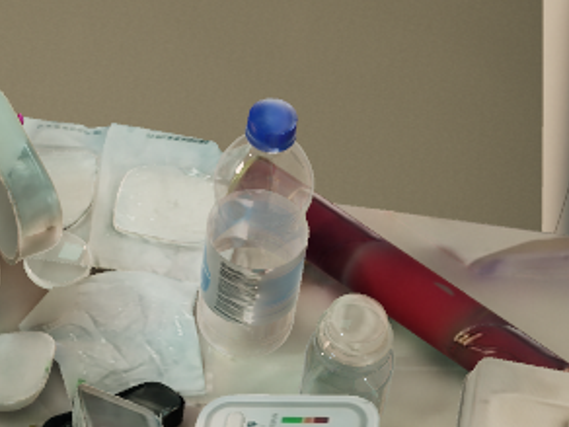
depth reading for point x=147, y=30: 3.0 meters.
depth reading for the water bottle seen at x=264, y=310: 1.7 meters.
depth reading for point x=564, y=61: 2.8 meters.
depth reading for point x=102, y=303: 1.8 meters.
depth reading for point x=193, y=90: 2.9 meters.
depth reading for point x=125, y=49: 2.9 meters.
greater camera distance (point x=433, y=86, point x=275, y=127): Point x=433, y=86.
